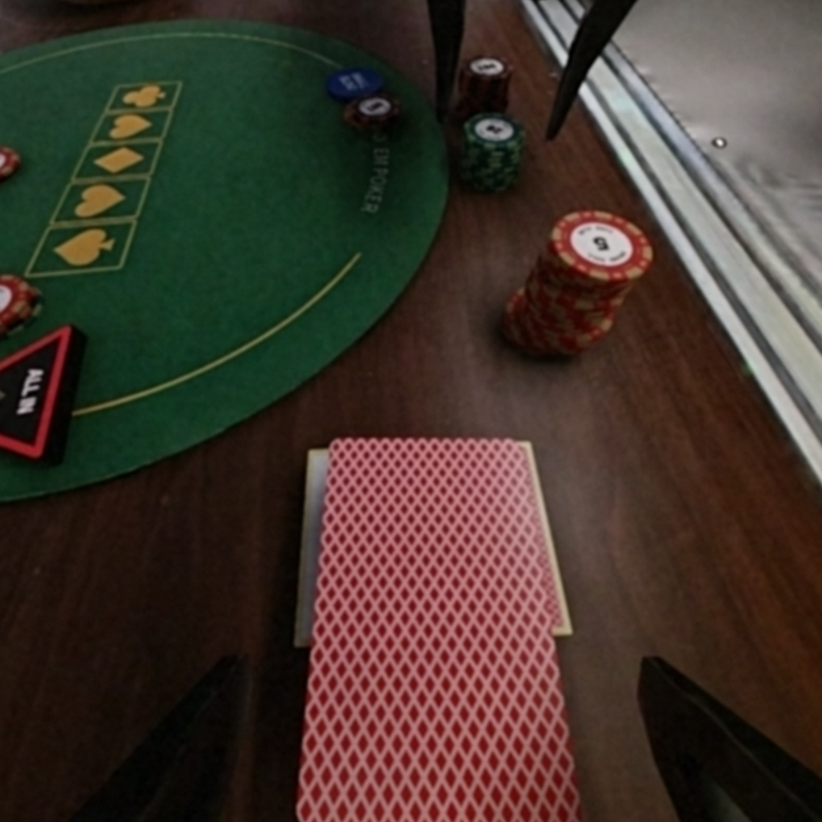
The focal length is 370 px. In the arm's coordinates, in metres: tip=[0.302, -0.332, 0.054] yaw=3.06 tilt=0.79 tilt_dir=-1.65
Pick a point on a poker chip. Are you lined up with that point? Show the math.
Poker chip: pixel (374, 112)
Going straight down, the gripper lands at: (438, 667)
Error right in the image ≈ -0.025 m
Error up in the image ≈ 0.331 m
Image right, in the arm's axes = (cos(yaw), sin(yaw)) = (cos(3.06), sin(3.06)) = (-0.997, 0.082)
Image up, in the arm's axes = (-sin(yaw), cos(yaw)) = (-0.082, -0.997)
Move = error right · image right + error up · image up = -0.025 · (-0.997, 0.082) + 0.331 · (-0.082, -0.997) = (-0.002, -0.332) m
Target = tip + move = (0.302, -0.332) + (-0.002, -0.332) = (0.300, -0.664) m
Distance to move = √((-0.002)² + (-0.332)²) = 0.332 m
Lined up (within 0.02 m)? 0.332 ≥ 0.02, so no
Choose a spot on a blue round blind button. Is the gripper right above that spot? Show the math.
Blue round blind button: pixel (367, 79)
Going straight down, the gripper lands at: (438, 667)
Error right in the image ≈ -0.033 m
Error up in the image ≈ 0.391 m
Image right, in the arm's axes = (cos(yaw), sin(yaw)) = (cos(3.06), sin(3.06)) = (-0.997, 0.082)
Image up, in the arm's axes = (-sin(yaw), cos(yaw)) = (-0.082, -0.997)
Move = error right · image right + error up · image up = -0.033 · (-0.997, 0.082) + 0.391 · (-0.082, -0.997) = (0.001, -0.393) m
Target = tip + move = (0.302, -0.332) + (0.001, -0.393) = (0.303, -0.725) m
Distance to move = √(0.001² + (-0.393)²) = 0.393 m
Lined up (within 0.02 m)? 0.393 ≥ 0.02, so no
